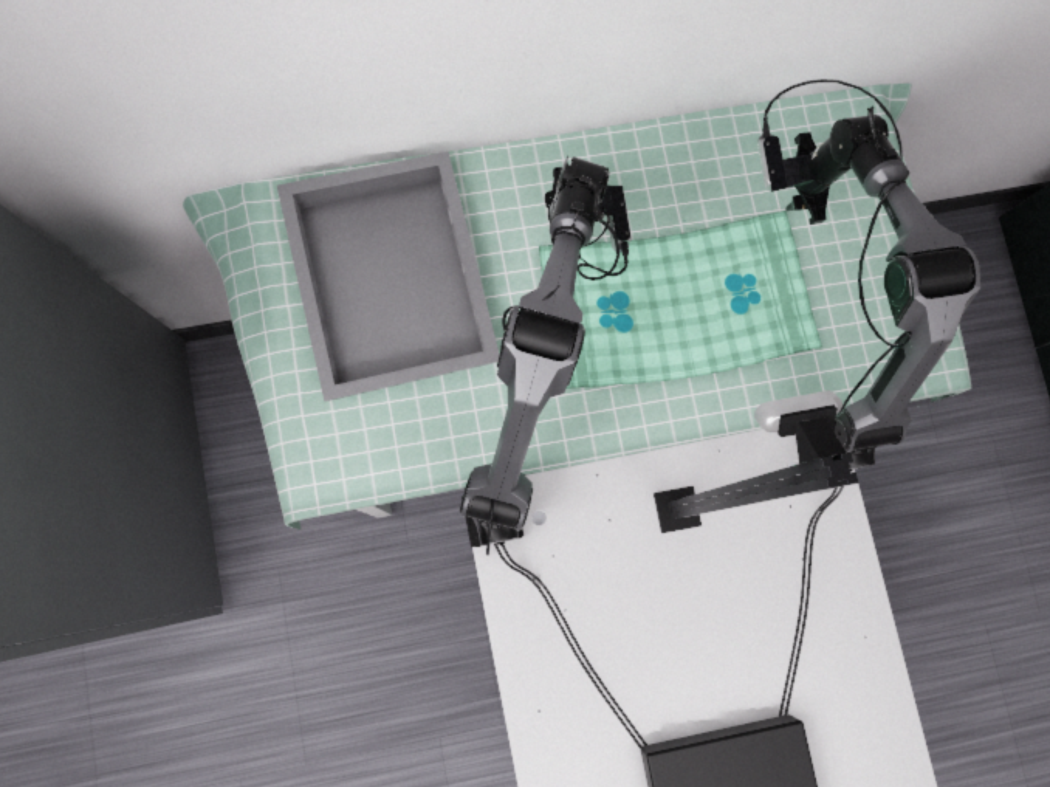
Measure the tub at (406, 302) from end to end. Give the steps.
Actual size ≈ 38.2 cm
Opposite edges: (365, 167), (412, 382)
Size in pixels = √((412 − 365)² + (382 − 167)²) = 220 px
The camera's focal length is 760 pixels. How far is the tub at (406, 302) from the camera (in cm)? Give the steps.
Distance from the camera = focal length × actual size ÷ size in pixels = 760 × 38.2 ÷ 220 = 132.0 cm
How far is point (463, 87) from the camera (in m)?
1.199
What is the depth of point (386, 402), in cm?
128.7
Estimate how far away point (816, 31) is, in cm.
124.2
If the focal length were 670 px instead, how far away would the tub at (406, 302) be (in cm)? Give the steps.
Distance from the camera = focal length × actual size ÷ size in pixels = 670 × 38.2 ÷ 220 = 116.3 cm
